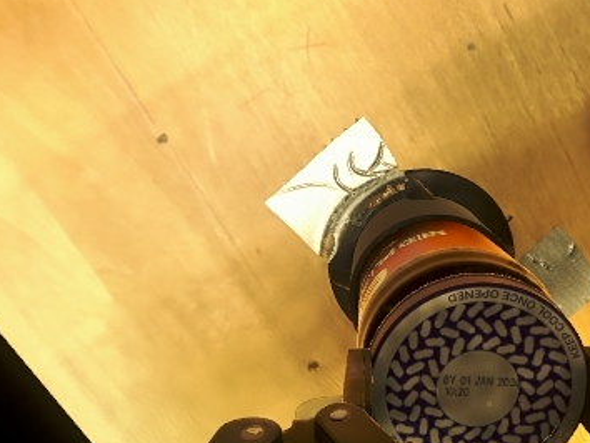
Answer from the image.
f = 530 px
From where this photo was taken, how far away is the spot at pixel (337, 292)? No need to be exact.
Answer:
30 cm
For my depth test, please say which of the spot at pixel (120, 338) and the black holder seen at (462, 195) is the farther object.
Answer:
the spot at pixel (120, 338)
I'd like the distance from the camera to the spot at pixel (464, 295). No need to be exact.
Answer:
14 cm
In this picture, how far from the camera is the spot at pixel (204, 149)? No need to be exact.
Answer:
30 cm
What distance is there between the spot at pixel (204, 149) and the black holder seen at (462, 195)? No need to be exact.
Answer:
14 cm
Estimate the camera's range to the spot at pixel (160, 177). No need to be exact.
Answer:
31 cm
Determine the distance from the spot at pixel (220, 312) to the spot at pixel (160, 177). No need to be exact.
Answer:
8 cm
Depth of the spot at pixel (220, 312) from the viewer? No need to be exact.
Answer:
32 cm
